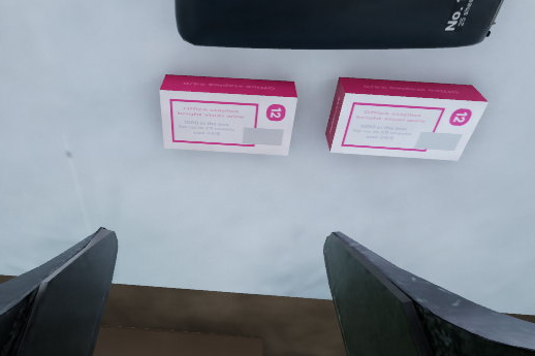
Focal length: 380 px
What forward distance along the gripper's axis separates the fingertips from the staple box at pixel (440, 111)?
A) 6.1cm
B) 17.3cm
C) 29.0cm
D) 10.3cm
A

How far forward, along the gripper's axis, is the surface at (370, 39) from the tips of the jaws?
A) 2.3cm
B) 4.4cm
B

How far should you strafe to line up with the surface at (443, 89)?
A) right: 10.9cm
B) left: 10.9cm
A

i need the depth for the surface at (443, 89)
A) 10.9cm
B) 18.5cm
C) 6.4cm
D) 3.8cm
B

In order to align with the staple box at pixel (440, 111), should the arm translate left or right?
A) right
B) left
A

